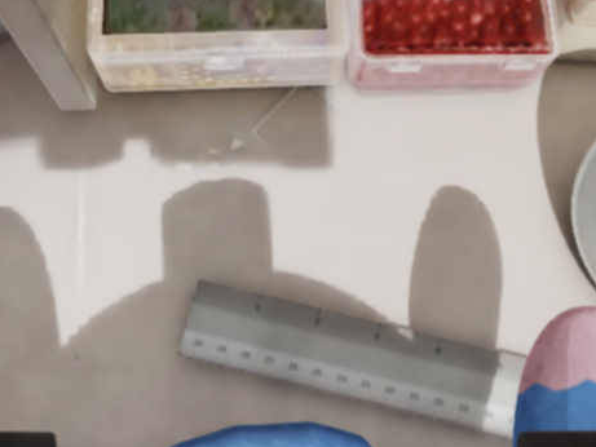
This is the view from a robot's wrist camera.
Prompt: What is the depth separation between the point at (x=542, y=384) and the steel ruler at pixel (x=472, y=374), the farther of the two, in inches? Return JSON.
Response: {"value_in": 3.3}

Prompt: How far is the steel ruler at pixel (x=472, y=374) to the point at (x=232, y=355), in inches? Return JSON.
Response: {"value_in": 3.9}

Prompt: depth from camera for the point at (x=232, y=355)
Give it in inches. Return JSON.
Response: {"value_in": 10.3}

